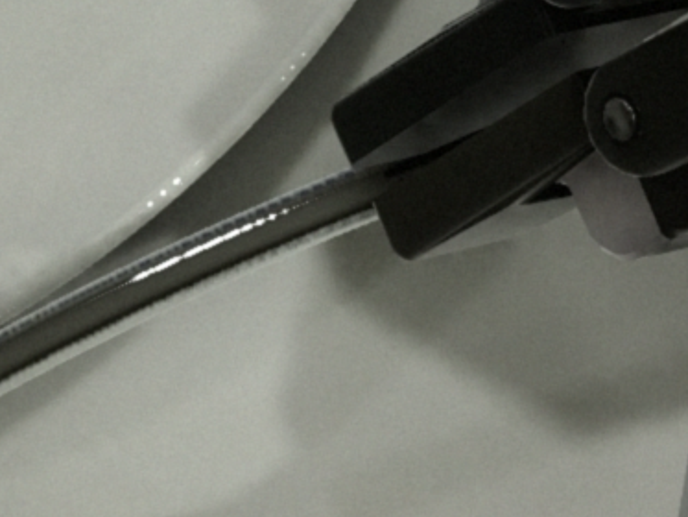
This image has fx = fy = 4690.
- For my depth test, please say which of the surface at (176,144) and the surface at (626,165) is the farther object.
1: the surface at (176,144)
2: the surface at (626,165)
- 1
- What is the depth value of the slender metal rod at (286,220)?
1: 50.0 centimeters
2: 97.7 centimeters
- 1
- Distance from camera to the surface at (106,370): does it exceed 25 centimeters?
1: Yes
2: No
- 1
- What is the distance between the camera and the surface at (294,80)?
1: 56.8 centimeters
2: 27.1 centimeters
3: 39.2 centimeters
- 1
- What's the straight distance from the surface at (106,370) over to the slender metal rod at (286,220)?
1: 2.4 centimeters
2: 6.7 centimeters
3: 4.0 centimeters
- 2
- From where this photo was taken, how far away is the surface at (550,397)?
1: 215.0 centimeters
2: 109.7 centimeters
3: 56.0 centimeters
- 3
